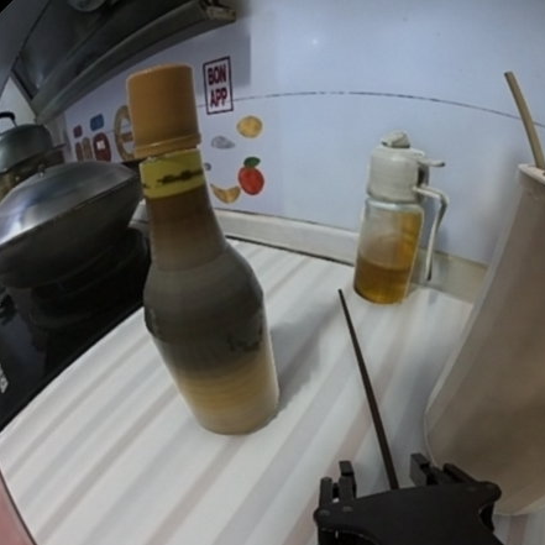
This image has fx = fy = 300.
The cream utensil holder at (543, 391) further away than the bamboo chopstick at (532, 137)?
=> no
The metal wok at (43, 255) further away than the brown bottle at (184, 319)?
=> yes
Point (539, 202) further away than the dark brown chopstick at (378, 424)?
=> no
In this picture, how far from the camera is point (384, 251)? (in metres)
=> It's 0.296 metres away.
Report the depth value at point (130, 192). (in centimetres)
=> The depth is 35.0 centimetres.
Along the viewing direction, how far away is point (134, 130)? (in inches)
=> Its depth is about 4.9 inches.
